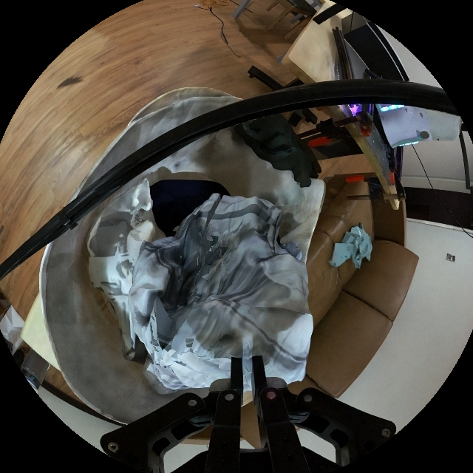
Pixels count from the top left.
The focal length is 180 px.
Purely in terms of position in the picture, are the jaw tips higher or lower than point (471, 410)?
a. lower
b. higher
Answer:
b
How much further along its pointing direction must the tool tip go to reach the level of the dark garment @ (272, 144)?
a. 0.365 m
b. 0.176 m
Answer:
b
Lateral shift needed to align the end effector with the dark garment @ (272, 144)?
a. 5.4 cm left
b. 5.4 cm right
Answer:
b
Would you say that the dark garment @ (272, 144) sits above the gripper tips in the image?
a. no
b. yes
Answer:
b
